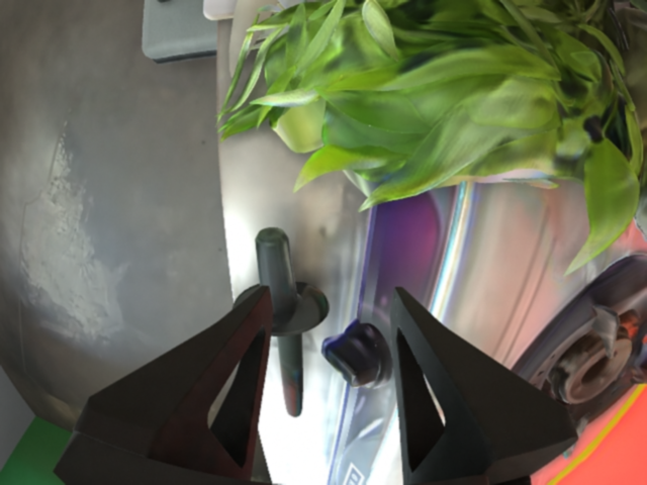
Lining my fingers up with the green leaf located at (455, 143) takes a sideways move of 4.6cm right.
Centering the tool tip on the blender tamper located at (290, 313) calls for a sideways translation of 3.2cm left.
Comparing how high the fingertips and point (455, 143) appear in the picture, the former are lower.
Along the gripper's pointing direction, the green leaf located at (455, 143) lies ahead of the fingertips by 3.0cm.
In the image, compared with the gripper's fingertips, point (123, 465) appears lower.
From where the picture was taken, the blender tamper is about 23.7cm away.
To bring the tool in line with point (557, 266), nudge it right.
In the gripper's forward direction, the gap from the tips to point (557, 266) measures 3.5cm.
